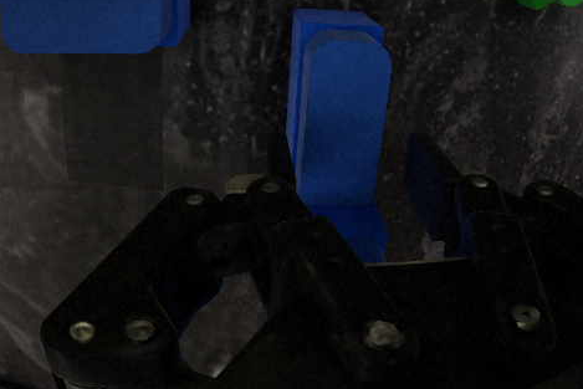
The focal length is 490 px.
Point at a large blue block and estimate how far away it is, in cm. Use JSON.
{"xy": [332, 139], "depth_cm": 17.0}
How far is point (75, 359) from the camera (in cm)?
6.8
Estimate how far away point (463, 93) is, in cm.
22.5
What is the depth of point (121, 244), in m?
0.097
